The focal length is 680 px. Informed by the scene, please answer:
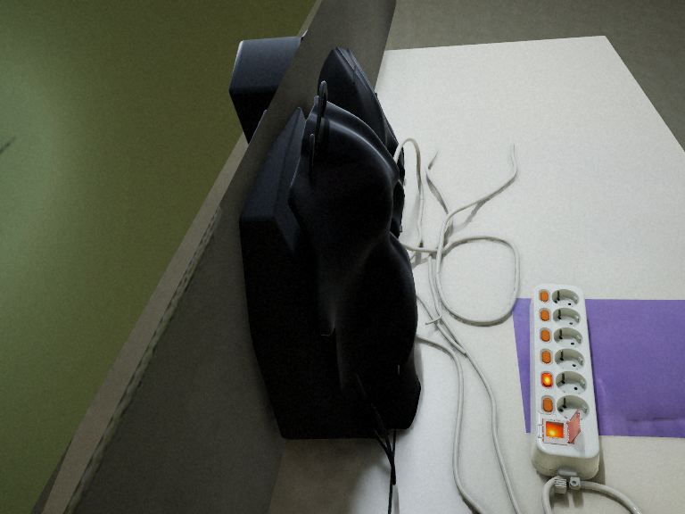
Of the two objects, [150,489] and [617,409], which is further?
[617,409]

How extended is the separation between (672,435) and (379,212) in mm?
471

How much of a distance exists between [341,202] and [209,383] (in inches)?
10.33

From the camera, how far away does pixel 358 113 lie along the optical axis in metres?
1.166

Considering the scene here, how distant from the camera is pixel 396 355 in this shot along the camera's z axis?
883 mm

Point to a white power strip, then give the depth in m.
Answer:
(554,334), 0.966 m

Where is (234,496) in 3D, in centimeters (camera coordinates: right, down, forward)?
(-11.1, 24.6, 69.6)

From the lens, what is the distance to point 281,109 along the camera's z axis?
0.839 m

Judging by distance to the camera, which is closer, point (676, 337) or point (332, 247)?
point (332, 247)

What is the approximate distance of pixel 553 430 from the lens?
840 millimetres

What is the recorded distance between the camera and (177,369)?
544mm

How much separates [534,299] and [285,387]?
0.442 metres

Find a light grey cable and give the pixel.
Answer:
(506, 479)

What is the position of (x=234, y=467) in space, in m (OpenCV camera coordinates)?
(-0.111, 0.215, 0.693)

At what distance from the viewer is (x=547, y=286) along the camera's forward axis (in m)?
1.042

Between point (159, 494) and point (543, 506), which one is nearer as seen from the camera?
point (159, 494)

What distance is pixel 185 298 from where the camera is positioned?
1.824 ft

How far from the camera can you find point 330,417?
2.672 ft

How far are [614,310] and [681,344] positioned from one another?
10.5 centimetres

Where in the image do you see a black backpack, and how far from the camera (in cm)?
(345,377), 79.7 cm
